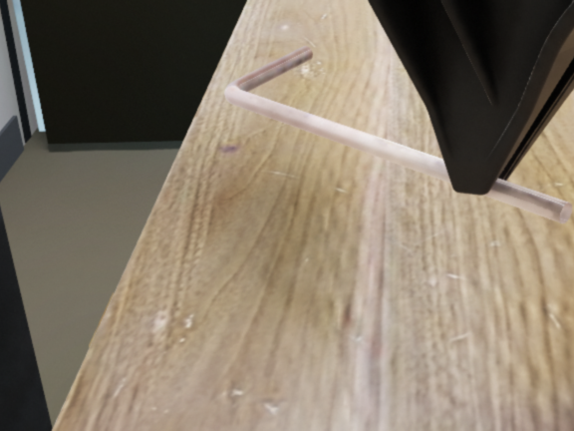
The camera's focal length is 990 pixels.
the depth at the point at x=464, y=213? Report lengths in cm. No need to be exact. Leave out the unit.
43

From this vantage point, how far off is the point at x=520, y=372? Report lengths in cm. No need to be exact. Leave out the unit.
33

Work out how far the point at x=25, y=252 is from the point at x=328, y=363. Report lengths in cm. No need to be exact. Leave out the unit.
192

Guess how far the point at x=441, y=124 is from the lens. Report lengths in cm. No need to be exact. Leave out the unit.
28

I want to know how far the point at x=247, y=279 is from the camera. Report lengths in cm. No need to be exact. Leave out the unit.
40

Checking: how far is the point at x=328, y=363 from my camera right now? Report lengths in cm. No need to be exact. Leave out the unit.
35

